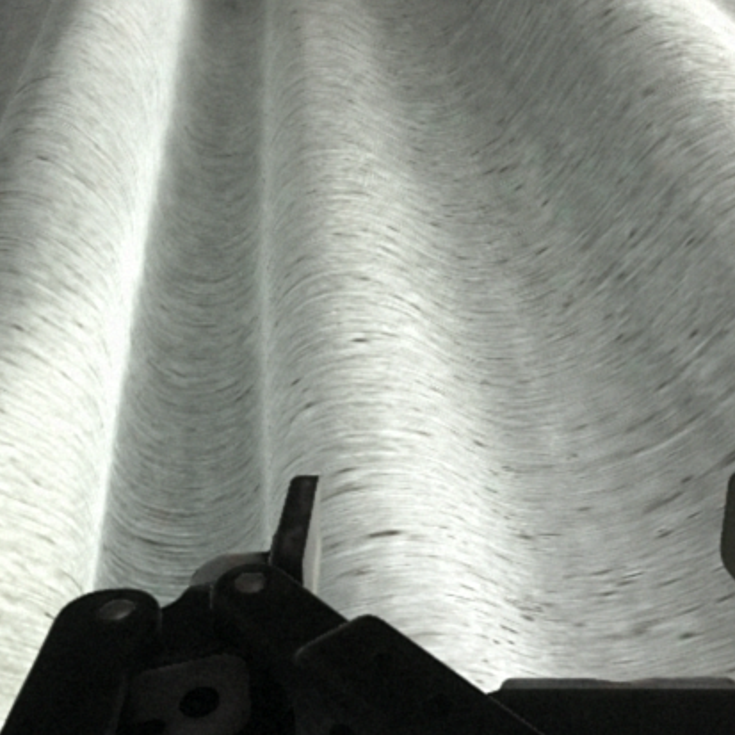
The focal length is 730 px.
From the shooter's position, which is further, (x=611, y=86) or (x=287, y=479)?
(x=611, y=86)

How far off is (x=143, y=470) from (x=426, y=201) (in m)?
0.240

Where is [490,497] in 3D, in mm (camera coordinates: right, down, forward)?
(53, 55, 319)

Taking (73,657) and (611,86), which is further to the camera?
(611,86)

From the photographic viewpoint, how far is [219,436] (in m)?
0.411

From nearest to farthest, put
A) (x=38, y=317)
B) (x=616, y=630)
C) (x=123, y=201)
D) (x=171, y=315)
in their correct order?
(x=38, y=317)
(x=616, y=630)
(x=123, y=201)
(x=171, y=315)

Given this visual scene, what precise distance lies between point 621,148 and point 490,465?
0.195 metres

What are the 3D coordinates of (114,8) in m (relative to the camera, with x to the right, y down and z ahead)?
(-0.144, -0.205, 0.403)

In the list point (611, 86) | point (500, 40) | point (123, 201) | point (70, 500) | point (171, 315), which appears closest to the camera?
point (70, 500)

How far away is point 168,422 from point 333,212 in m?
0.150

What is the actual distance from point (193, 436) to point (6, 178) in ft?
0.588

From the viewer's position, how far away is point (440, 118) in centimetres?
54.7

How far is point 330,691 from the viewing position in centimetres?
8.7

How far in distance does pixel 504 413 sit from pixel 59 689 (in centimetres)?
29.1

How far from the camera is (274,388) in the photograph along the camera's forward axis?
13.76 inches

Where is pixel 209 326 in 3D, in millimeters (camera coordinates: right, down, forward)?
(-103, -27, 471)

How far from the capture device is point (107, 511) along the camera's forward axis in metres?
0.331

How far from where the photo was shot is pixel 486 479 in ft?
1.066

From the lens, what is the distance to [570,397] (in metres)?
0.365

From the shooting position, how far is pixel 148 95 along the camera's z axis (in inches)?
15.99

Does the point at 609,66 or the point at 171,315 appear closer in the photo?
the point at 609,66

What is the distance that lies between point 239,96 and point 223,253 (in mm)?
238

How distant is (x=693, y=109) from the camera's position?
36.7 cm
